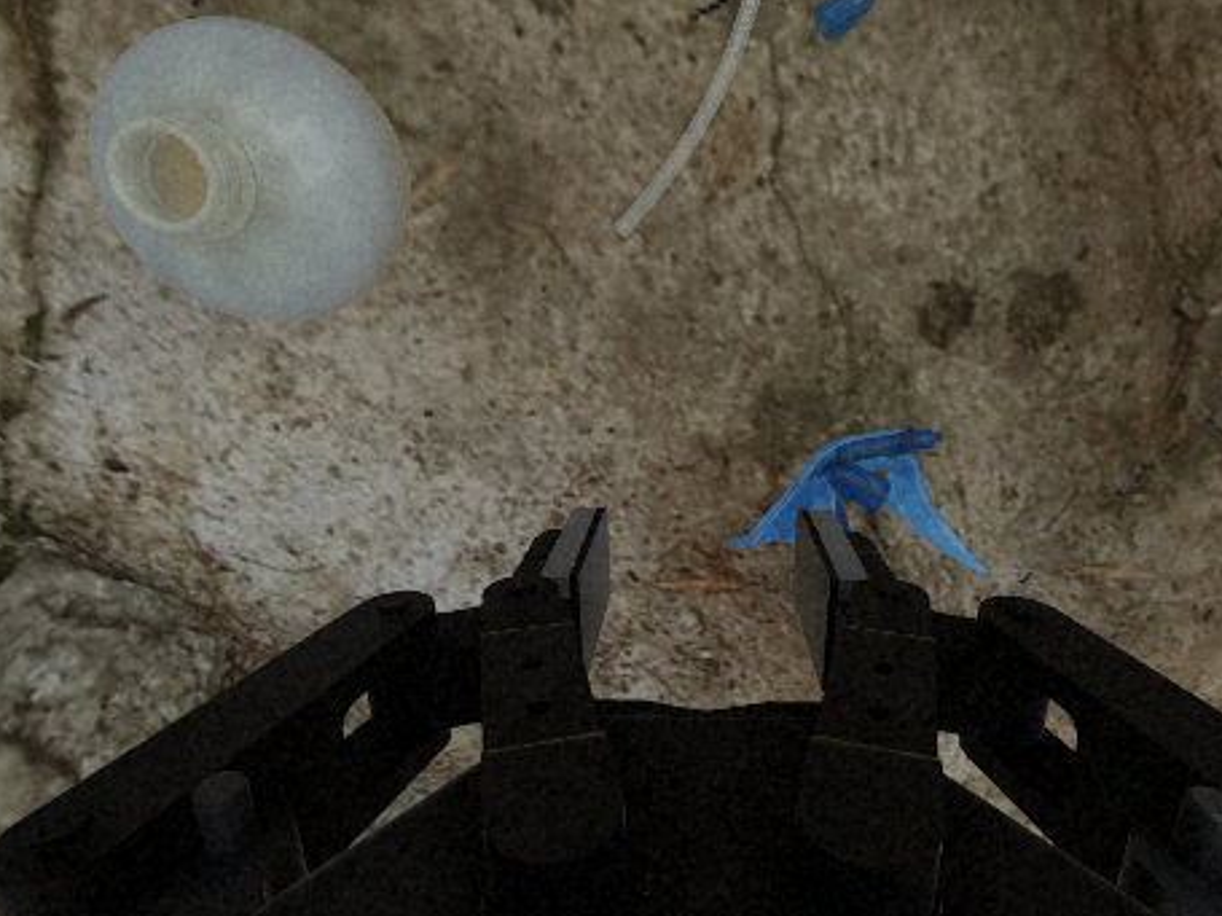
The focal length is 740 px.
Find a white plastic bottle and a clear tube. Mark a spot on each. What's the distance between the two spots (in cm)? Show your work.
White plastic bottle: pixel (269, 175), depth ~ 19.0 cm
Clear tube: pixel (734, 41), depth ~ 23.7 cm
Gap in the image plane ~ 13.8 cm
Depth gap = 23.7 - 19.0 = 4.7 cm
Total distance = sqrt(gap in the image plane**2 + depth gap**2) = sqrt(13.8**2 + 4.7**2) = 14.6 cm
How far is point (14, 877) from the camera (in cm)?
6.5
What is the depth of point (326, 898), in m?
0.06
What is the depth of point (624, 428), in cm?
29.0
